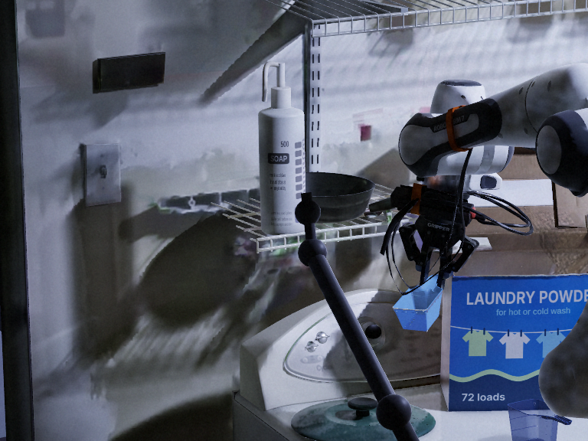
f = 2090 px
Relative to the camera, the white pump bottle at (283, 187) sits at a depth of 3.6m.
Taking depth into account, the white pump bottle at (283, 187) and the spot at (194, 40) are 0.4m apart.
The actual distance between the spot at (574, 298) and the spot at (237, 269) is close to 0.7m.
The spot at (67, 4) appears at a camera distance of 3.7m.
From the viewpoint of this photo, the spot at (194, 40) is 3.8m away.
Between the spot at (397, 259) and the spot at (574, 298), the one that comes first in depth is the spot at (574, 298).
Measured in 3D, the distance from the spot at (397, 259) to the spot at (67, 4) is 0.9m.
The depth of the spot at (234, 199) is 3.9m.
